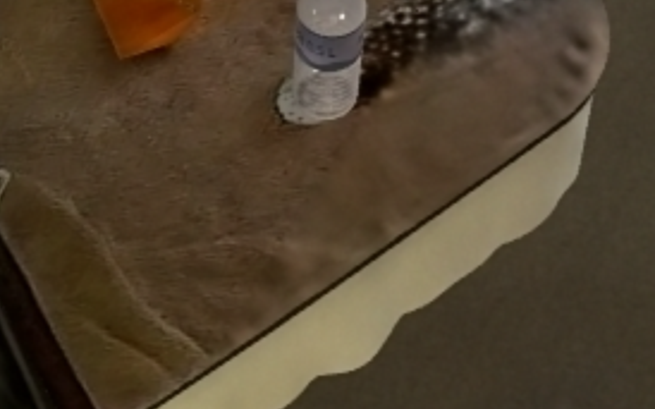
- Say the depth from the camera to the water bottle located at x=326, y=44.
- Around 1.83 metres.
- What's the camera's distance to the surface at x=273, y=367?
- Maybe 1.92 metres.
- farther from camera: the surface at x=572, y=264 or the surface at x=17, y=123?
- I'd go with the surface at x=572, y=264.
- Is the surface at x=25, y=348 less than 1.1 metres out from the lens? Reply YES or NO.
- NO.
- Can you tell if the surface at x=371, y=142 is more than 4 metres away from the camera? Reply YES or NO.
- NO.
